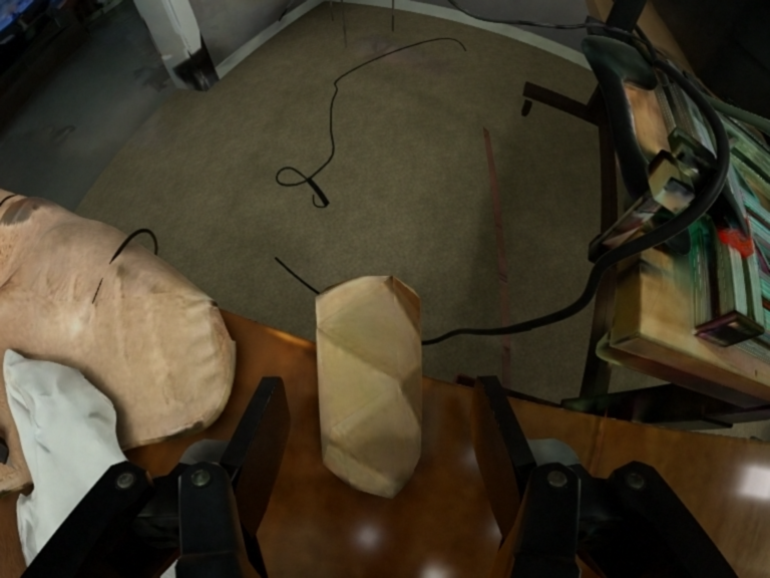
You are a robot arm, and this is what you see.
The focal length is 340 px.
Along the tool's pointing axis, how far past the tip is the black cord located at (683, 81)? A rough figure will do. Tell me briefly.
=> 8cm or so.
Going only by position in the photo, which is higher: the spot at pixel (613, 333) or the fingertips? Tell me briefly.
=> In the photo, the spot at pixel (613, 333) appears higher than the fingertips.
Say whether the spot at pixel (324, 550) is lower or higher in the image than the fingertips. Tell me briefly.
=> The spot at pixel (324, 550) is lower in the image.
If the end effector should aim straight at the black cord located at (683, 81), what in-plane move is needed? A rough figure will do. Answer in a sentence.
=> 19cm to the right and 14cm up should do it.
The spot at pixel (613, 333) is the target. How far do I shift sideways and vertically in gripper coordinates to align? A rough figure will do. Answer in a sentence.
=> To center the spot at pixel (613, 333) on the tool axis, the gripper moves 14cm to the right and 2cm down.
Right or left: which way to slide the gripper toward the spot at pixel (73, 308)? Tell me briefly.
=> Left, that's it.
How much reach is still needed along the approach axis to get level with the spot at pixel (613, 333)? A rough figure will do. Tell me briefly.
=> 7cm from the fingertips.
